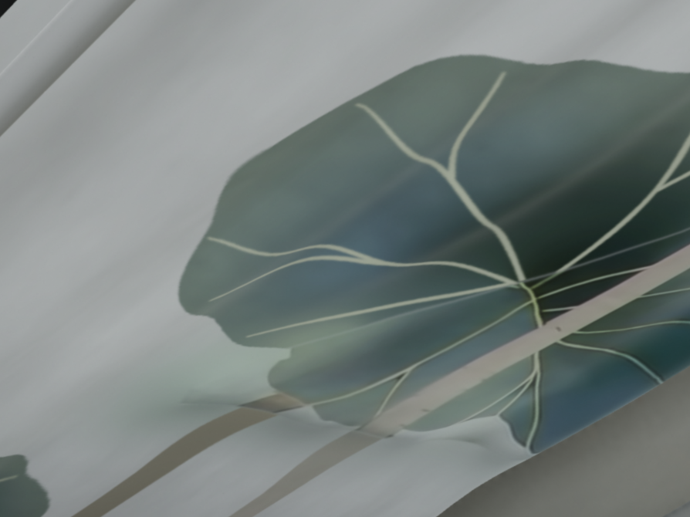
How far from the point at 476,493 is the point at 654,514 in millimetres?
266

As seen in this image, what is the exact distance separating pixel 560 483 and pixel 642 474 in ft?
0.384

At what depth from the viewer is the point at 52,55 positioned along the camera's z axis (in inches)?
32.67

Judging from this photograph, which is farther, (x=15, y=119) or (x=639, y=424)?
(x=639, y=424)

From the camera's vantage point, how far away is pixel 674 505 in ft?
6.337

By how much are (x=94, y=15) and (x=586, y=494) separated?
1329 mm

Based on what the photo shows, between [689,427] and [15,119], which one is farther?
[689,427]

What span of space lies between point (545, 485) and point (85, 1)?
4.469 ft

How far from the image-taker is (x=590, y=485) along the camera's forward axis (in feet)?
6.624

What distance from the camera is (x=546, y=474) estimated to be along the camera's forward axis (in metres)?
2.069

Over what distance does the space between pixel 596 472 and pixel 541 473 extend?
0.082m

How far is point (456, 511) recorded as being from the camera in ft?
7.079

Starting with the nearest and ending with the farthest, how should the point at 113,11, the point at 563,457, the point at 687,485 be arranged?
the point at 113,11, the point at 687,485, the point at 563,457

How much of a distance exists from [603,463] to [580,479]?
3.8cm

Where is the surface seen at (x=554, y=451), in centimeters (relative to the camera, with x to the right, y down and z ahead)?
(24.9, 22.8, 206.8)

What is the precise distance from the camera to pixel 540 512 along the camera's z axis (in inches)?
81.22

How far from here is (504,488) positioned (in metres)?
2.111

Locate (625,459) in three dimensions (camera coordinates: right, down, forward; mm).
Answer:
(320, 230, 1992)

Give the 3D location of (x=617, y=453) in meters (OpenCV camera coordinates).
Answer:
(0.313, 0.224, 2.001)

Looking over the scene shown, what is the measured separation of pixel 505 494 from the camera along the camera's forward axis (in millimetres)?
2107

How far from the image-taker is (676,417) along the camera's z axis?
6.411 ft

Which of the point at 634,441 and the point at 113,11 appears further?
the point at 634,441

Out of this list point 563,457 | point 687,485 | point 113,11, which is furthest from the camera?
point 563,457
